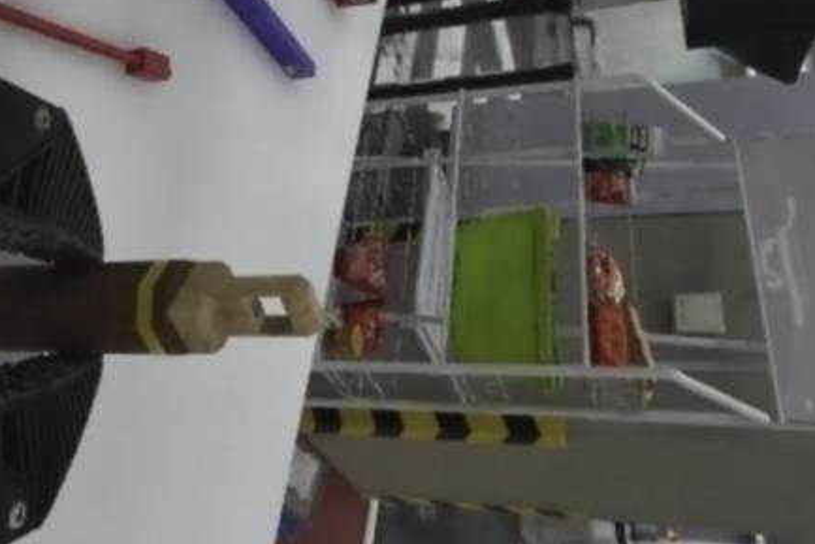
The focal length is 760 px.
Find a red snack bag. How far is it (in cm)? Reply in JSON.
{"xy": [354, 260], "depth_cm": 170.7}
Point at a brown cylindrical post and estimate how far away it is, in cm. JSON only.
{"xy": [136, 290], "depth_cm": 17.5}
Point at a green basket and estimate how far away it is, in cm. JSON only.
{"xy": [499, 260], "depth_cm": 161.2}
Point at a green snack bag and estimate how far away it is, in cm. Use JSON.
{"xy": [607, 134], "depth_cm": 178.6}
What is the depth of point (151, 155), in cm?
38.1
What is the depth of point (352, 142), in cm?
65.4
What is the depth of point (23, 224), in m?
0.145
